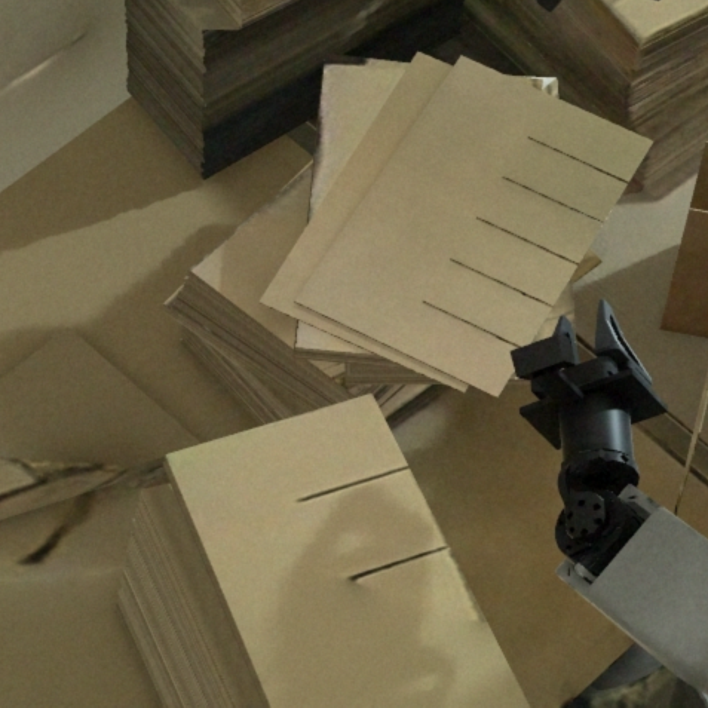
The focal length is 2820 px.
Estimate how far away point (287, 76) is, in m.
2.772
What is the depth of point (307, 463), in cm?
237.7
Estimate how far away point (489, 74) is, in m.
2.608
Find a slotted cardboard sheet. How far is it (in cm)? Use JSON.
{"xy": [466, 174], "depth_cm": 254.2}
